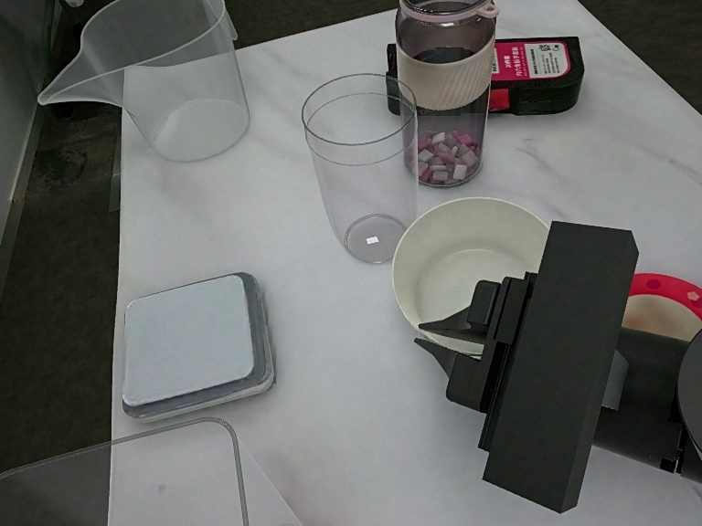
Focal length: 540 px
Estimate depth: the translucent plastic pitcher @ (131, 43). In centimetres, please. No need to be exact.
Depth: 61cm.
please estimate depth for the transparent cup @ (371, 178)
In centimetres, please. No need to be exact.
The camera is 39cm from the transparent cup @ (371, 178).
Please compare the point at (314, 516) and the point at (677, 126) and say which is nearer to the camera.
Going with the point at (314, 516).
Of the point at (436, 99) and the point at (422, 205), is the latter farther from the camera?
yes
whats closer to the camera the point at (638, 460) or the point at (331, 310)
It's the point at (638, 460).
